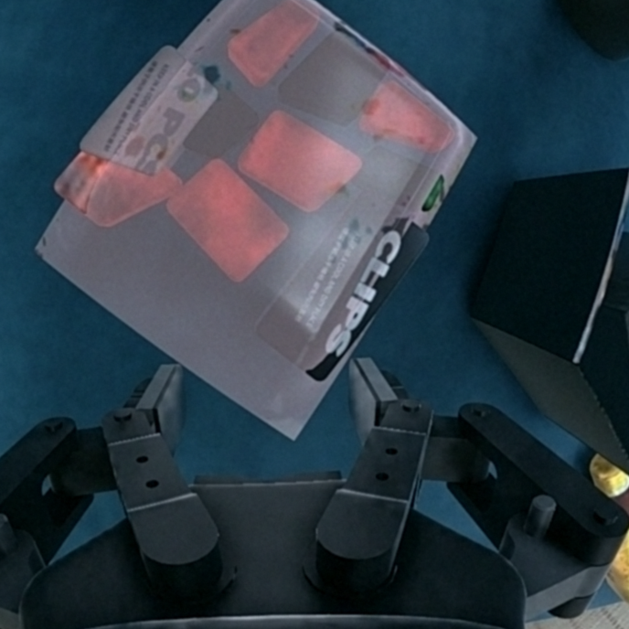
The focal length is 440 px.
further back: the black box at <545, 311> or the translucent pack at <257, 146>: the black box
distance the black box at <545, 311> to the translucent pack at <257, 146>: 0.142 meters
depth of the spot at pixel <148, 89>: 0.121 meters
